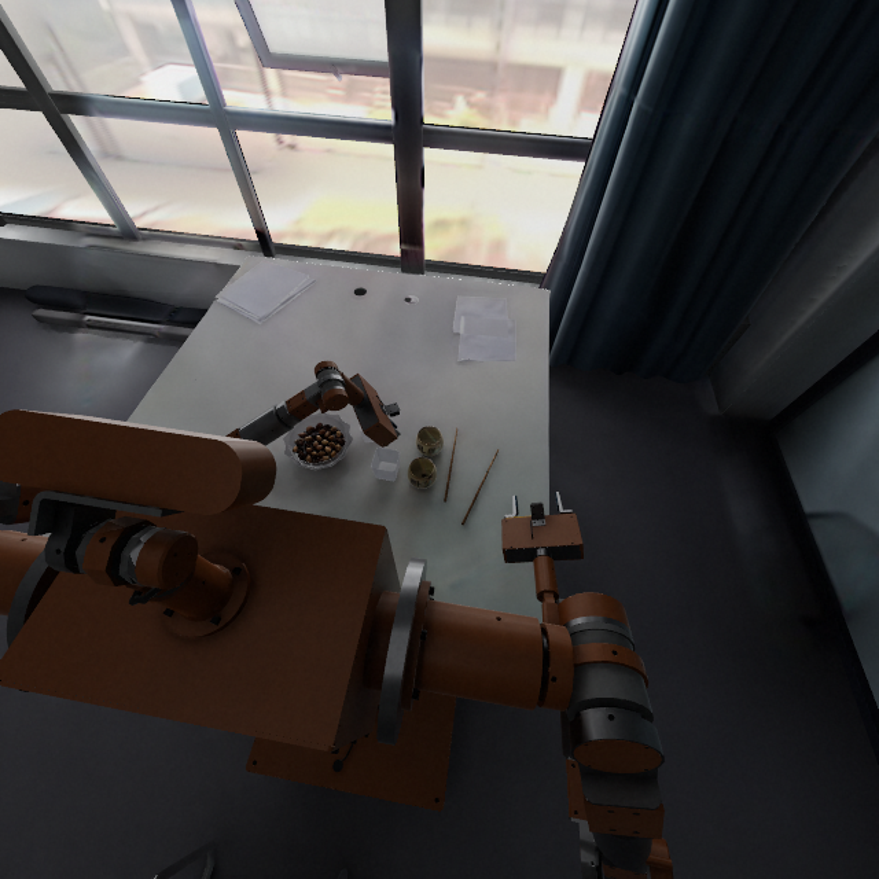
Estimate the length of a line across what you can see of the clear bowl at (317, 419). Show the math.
Real size ~ 17.7 cm
Edge pixels: (295, 465), (341, 419)
Size in pixels = sqrt((341 - 295)**2 + (465 - 419)**2) = 65 px
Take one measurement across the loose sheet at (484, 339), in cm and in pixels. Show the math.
Real size ~ 19.2 cm
Edge pixels: (460, 339), (516, 339)
Size in pixels = 516 - 460 = 56 px
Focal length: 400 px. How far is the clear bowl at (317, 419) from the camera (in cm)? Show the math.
Distance from the camera = focal length * real size / size in pixels = 400 * 17.7 / 65 = 108.9 cm
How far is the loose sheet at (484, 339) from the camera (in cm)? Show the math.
Distance from the camera = focal length * real size / size in pixels = 400 * 19.2 / 56 = 137.1 cm
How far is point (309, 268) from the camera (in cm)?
158.4
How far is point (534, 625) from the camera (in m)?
0.391
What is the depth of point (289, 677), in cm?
30.8
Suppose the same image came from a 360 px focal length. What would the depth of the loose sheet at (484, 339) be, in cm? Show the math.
Distance from the camera = focal length * real size / size in pixels = 360 * 19.2 / 56 = 123.4 cm
